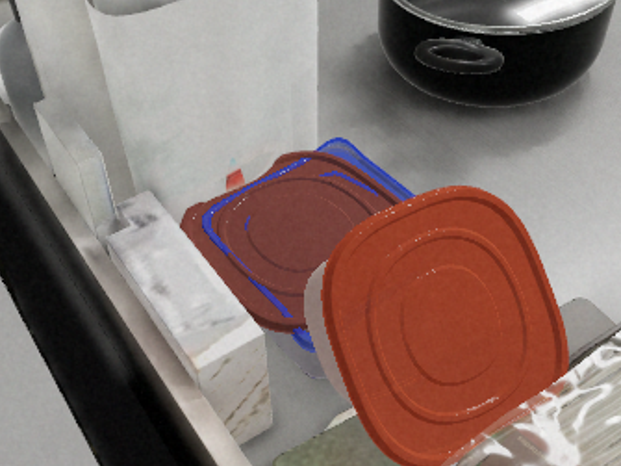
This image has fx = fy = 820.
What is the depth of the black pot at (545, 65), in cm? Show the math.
True size ~ 22.3 cm
Edges: (378, 14), (592, 64)
Apparent size = sqrt((592 - 378)**2 + (64 - 14)**2) = 220 px
Distance = focal length * true size / apparent size = 820 * 22.3 / 220 = 83.1 cm
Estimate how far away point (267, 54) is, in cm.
63.3
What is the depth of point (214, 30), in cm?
58.1
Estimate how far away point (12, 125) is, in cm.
76.3
